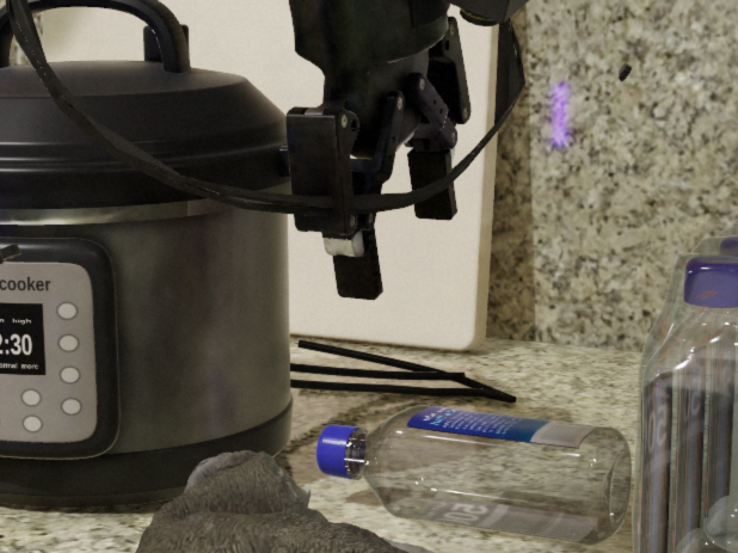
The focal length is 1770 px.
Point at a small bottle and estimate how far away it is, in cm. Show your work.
Pixel: (461, 469)
Opposite edges: (345, 456), (630, 489)
Size in the image = √((630 - 345)² + (489 - 456)²) = 287 px
Actual size ≈ 16.4 cm
Depth = focal length · actual size / size in the image = 1770 · 16.4 / 287 = 101.1 cm
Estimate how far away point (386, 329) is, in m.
1.444
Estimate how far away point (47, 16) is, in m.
1.582
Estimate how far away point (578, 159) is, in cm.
140.7
